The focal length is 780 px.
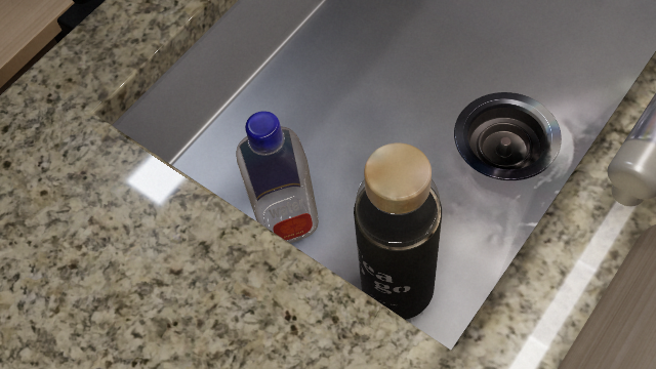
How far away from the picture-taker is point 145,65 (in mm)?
728

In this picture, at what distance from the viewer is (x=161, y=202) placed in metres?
0.650

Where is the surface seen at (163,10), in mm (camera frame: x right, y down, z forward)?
(-160, -169, 757)

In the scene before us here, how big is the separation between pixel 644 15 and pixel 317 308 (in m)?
0.584

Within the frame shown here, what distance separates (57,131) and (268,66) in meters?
0.303

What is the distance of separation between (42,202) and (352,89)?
385 mm

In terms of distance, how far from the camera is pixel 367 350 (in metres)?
0.574

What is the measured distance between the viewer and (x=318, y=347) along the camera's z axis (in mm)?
578

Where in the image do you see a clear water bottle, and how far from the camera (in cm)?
[290,198], 72.3 cm

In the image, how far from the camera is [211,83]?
2.840ft

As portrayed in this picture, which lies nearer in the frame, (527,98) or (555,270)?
(555,270)

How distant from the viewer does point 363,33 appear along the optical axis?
94.4 cm

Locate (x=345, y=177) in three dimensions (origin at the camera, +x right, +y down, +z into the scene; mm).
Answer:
(19, -7, 847)

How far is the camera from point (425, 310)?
76.4cm

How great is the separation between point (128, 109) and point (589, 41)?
20.91 inches

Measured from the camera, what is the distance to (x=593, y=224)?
24.01 inches

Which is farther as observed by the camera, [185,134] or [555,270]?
[185,134]

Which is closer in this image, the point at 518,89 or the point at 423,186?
the point at 423,186
